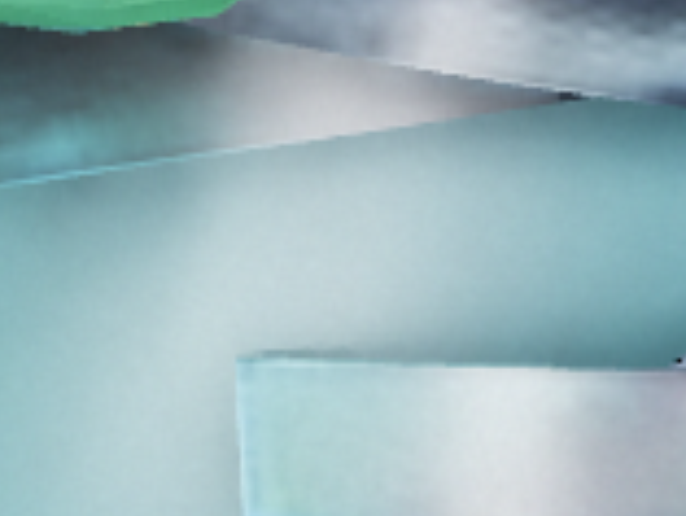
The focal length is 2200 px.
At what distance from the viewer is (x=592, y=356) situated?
221mm

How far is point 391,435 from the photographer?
0.218 m

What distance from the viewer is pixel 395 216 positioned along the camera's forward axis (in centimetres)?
21.7

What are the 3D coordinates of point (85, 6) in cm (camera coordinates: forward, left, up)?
(16.5, 1.9, 1.9)

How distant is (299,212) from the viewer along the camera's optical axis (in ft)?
0.714

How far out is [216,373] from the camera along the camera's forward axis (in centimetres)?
22.2

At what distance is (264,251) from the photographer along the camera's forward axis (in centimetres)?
21.9

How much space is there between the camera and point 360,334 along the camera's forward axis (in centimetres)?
22.1

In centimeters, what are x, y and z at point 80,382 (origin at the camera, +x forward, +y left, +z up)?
(22.3, 2.6, -1.3)

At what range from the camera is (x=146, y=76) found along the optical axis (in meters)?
0.211

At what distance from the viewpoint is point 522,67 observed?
20.4cm
